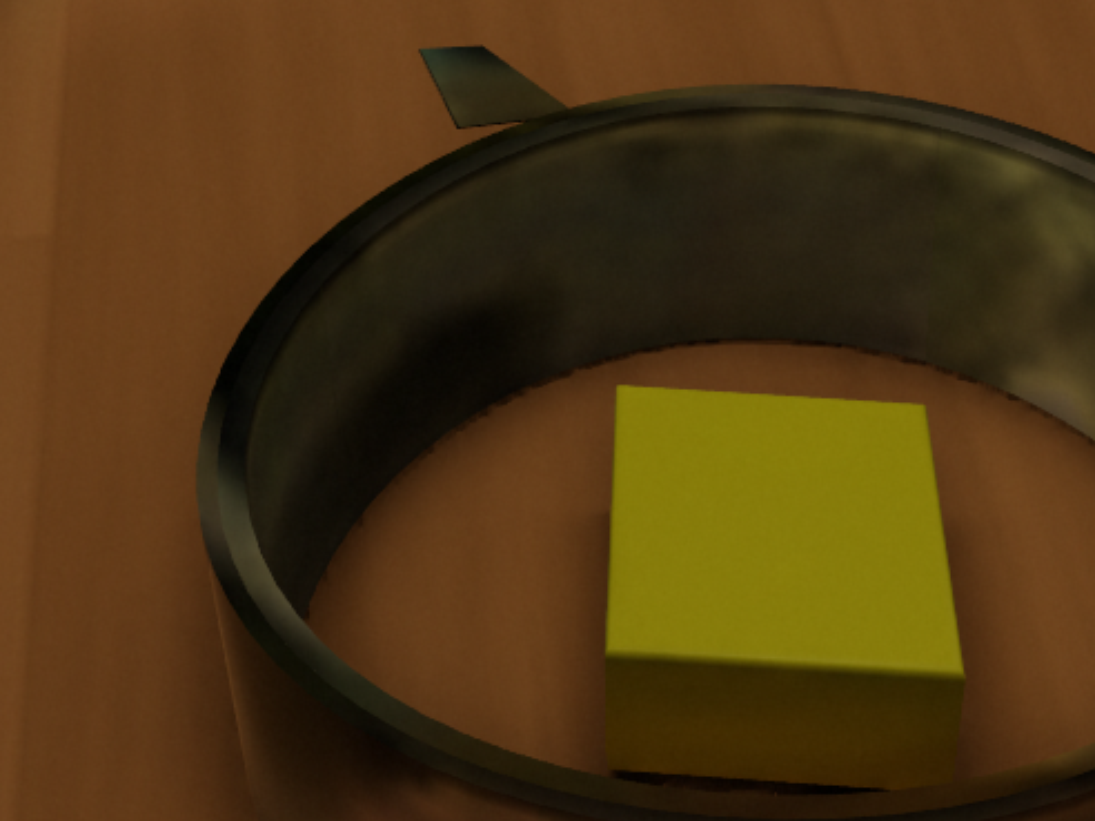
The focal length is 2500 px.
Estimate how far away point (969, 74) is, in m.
0.264
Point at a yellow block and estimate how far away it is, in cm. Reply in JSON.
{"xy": [719, 590], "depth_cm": 18.9}
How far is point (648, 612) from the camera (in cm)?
18.7
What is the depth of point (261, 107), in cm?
25.9
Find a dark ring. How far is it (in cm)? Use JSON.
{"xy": [913, 194], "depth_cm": 22.0}
